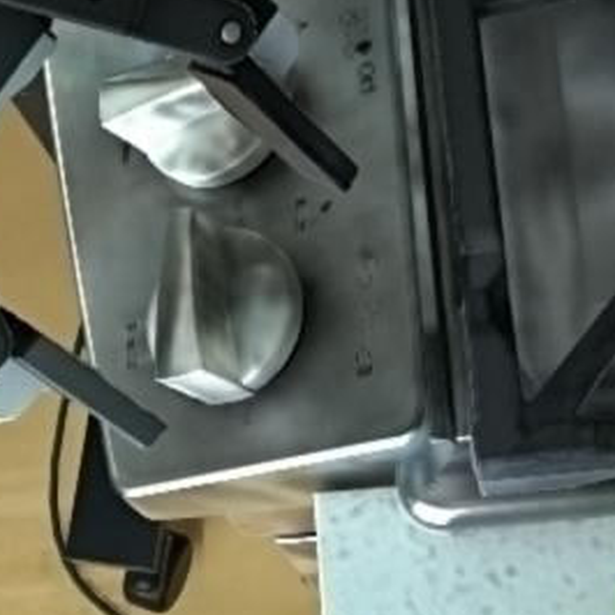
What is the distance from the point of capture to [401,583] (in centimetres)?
45.0

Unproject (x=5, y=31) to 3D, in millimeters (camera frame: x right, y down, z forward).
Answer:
(-53, -48, 269)

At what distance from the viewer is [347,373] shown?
1.462ft

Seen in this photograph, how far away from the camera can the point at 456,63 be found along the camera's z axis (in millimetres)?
455

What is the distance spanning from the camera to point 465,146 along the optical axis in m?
0.446

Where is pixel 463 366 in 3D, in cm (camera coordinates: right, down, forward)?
(4.5, 1.7, 44.2)

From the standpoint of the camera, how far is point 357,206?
18.11 inches

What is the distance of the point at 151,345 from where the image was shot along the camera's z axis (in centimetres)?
46.4

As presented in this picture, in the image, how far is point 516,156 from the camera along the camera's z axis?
521 mm

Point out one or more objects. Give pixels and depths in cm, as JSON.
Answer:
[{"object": "range knob", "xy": [243, 322], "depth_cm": 44.7}]

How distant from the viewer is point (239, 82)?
0.294 metres

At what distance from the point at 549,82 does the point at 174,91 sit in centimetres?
14.3
